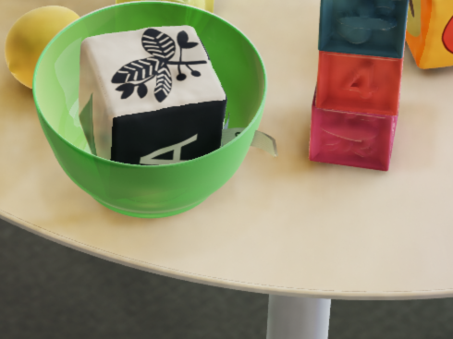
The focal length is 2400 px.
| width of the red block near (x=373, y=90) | 5 cm |
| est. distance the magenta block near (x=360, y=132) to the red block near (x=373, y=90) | 4 cm |
